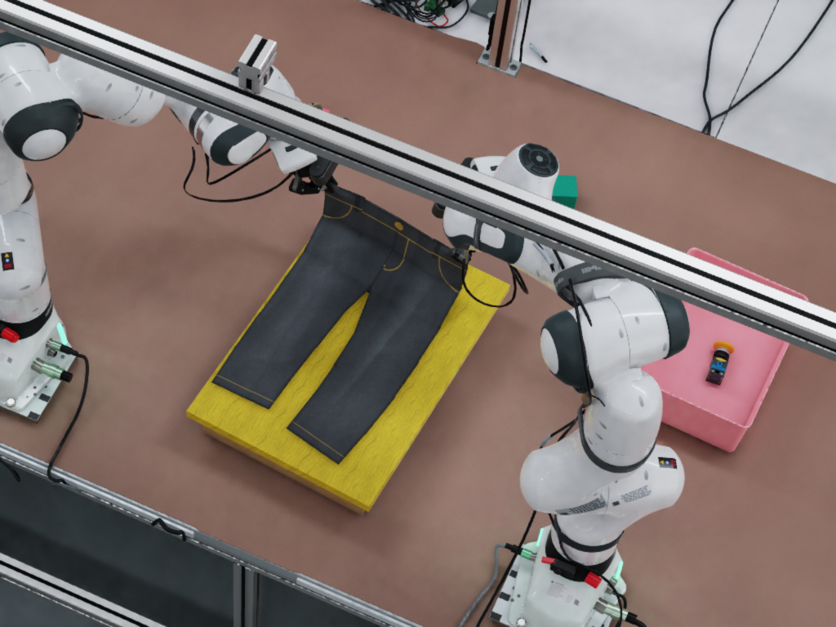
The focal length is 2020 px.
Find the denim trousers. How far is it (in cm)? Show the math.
Position in the image: (402, 259)
Opposite edges: (277, 287), (415, 367)
Size in pixels = √((415 - 277)² + (367 - 287)²) = 160 px
Real size ≈ 29.1 cm
Depth = focal length · real size / size in pixels = 2020 · 29.1 / 160 = 367.4 cm
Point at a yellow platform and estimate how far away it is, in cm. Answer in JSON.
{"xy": [227, 424], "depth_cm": 344.8}
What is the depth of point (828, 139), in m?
4.007
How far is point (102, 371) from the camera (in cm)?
358.5
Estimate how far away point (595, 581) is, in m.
3.276
